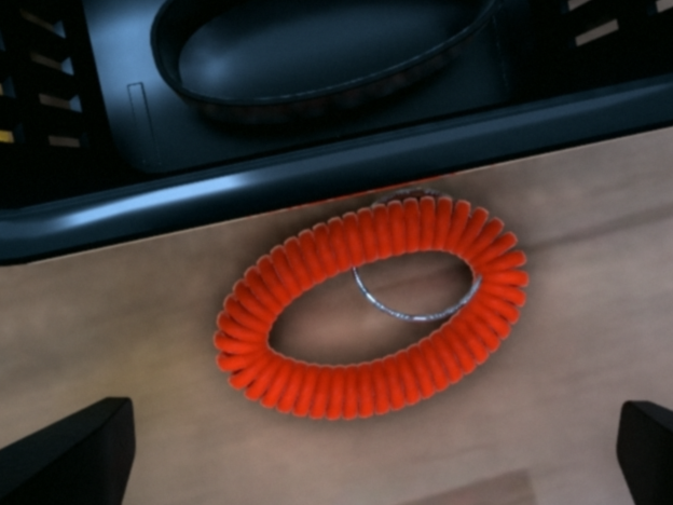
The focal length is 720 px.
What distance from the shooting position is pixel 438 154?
81mm

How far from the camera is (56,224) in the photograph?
79mm

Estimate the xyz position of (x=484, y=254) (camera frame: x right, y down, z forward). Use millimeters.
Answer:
(28, 0, 135)

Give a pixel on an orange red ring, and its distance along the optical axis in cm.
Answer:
(264, 374), 13.5 cm

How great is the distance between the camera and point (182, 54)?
138 millimetres

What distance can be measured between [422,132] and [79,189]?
0.056 m

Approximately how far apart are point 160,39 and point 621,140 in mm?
91

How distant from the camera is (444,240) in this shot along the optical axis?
135 millimetres

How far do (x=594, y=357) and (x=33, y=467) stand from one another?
10.8 cm

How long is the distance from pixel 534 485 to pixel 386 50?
9.2 centimetres

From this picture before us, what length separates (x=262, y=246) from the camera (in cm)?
14.5

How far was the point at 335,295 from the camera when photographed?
0.476 feet

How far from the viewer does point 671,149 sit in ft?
0.475

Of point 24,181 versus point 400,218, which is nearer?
point 24,181

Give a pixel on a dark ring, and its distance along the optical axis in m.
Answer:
(168,31), 0.125 m

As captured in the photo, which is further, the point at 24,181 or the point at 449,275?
the point at 449,275

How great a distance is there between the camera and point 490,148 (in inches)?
3.20

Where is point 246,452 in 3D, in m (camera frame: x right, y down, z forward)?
(-0.018, 0.041, 0.146)
